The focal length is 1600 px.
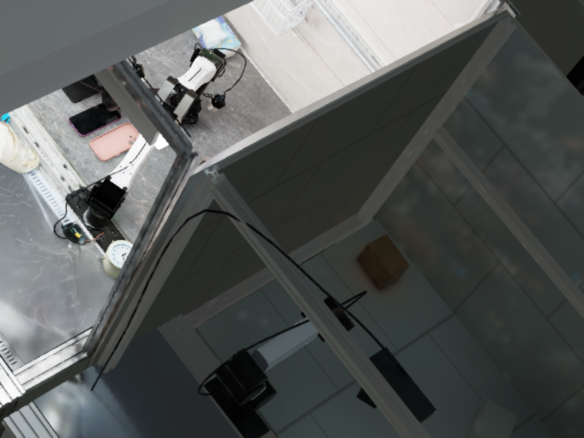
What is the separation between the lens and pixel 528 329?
4477mm

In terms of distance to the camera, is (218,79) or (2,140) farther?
(218,79)

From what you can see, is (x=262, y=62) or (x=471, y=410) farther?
(x=262, y=62)

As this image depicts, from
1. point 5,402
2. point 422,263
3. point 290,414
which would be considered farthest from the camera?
point 422,263

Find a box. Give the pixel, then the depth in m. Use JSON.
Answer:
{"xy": [371, 258], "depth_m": 4.568}

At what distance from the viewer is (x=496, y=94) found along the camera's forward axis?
4.167 metres

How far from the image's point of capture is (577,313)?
4.299m

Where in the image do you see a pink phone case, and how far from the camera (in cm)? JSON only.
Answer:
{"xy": [115, 143], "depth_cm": 454.6}

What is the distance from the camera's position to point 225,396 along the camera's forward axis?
13.942 feet

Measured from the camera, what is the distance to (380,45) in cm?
444.4

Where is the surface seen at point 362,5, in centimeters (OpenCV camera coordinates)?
(19.5, -59.1, 442.4)

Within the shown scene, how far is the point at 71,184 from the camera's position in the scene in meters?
4.431

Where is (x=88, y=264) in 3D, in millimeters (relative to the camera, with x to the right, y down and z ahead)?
(-550, 122, 4318)

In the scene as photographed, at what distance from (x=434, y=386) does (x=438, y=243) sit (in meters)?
0.415

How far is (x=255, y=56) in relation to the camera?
4.879 m

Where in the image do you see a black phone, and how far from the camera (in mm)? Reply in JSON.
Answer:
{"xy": [93, 114], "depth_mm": 4564}

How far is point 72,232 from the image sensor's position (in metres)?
4.365

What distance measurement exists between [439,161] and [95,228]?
967 mm

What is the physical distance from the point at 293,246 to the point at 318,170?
0.581m

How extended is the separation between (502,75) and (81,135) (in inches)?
47.49
